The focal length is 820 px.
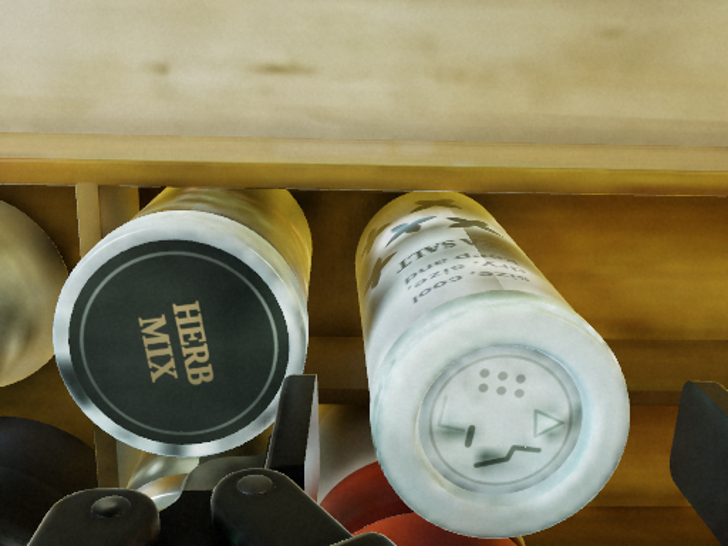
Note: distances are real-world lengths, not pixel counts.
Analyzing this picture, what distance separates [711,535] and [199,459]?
17.7 centimetres

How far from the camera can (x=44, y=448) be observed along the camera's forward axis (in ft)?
0.854

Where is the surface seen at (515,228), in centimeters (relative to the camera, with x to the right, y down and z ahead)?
(4.8, -1.4, 26.1)

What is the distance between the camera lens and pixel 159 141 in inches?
9.43

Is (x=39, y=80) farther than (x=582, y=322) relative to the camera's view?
Yes

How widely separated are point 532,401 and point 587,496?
0.022 m

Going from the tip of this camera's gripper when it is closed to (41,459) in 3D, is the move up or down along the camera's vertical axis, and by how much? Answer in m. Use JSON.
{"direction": "down", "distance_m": 0.031}

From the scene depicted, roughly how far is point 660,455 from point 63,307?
0.689 ft

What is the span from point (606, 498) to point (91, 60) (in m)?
0.225

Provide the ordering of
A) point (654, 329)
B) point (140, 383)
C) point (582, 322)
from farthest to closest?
point (654, 329), point (140, 383), point (582, 322)

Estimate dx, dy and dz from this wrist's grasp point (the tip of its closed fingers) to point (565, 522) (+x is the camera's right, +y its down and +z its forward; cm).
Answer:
(4.2, 5.8, 11.2)

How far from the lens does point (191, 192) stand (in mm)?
204

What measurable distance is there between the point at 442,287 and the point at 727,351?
143 mm

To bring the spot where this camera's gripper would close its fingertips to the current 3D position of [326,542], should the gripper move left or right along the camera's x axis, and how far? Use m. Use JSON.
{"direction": "left", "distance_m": 0.031}

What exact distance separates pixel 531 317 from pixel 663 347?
137 millimetres

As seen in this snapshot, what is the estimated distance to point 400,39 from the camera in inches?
9.80

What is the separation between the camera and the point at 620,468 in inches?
11.32

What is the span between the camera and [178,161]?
0.207 meters

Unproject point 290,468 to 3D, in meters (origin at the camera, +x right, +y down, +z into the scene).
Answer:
(-0.011, 0.029, 0.123)

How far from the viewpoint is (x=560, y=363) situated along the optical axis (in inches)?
6.02

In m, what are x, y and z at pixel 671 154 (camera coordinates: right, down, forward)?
(0.090, -0.035, 0.241)

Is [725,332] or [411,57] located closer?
[411,57]

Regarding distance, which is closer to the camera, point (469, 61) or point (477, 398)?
point (477, 398)

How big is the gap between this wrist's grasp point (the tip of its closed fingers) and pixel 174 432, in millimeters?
70

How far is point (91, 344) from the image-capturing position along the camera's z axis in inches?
6.84

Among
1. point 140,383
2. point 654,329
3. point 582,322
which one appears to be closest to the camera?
point 582,322

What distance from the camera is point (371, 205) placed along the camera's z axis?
0.257 meters
